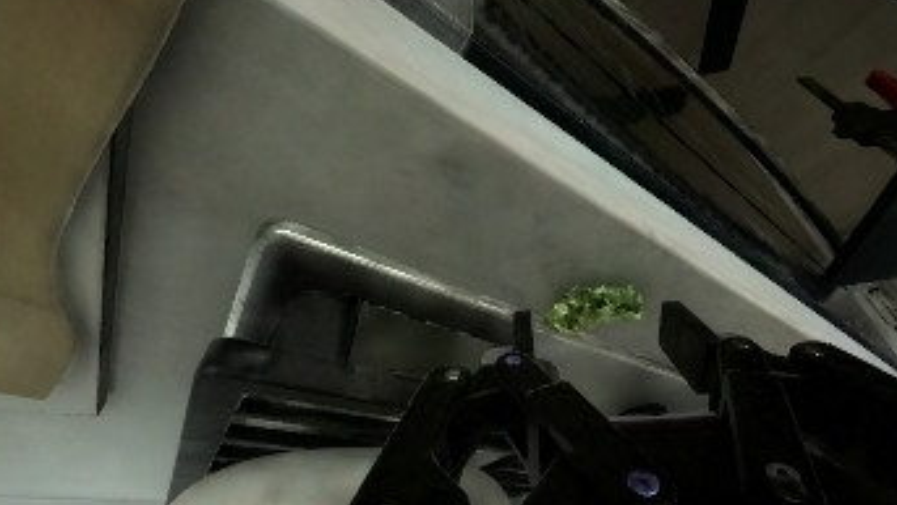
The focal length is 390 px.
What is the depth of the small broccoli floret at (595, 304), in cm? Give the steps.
Physical size ≈ 4.5 cm
Edges: (544, 315), (643, 295)
Size in the image = √((643 − 544)² + (315 − 295)²) = 101 px
Distance from the camera = focal length × physical size / size in the image = 390 × 4.5 / 101 = 17.4 cm
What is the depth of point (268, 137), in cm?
11.6
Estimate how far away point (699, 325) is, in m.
0.14
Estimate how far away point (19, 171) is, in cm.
10.2
